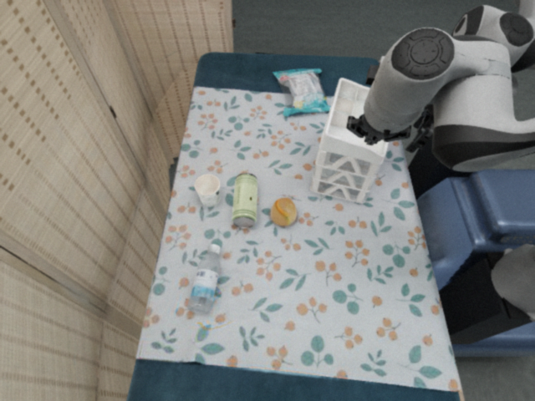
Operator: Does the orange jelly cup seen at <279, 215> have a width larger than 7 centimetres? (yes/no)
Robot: Yes
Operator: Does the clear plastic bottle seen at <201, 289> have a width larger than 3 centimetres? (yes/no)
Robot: Yes
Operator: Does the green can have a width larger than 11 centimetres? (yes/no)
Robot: No
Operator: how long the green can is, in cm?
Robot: 15.5
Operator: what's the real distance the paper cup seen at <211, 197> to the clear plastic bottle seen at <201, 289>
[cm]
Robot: 25.6
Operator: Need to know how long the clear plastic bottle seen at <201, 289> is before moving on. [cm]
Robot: 14.8
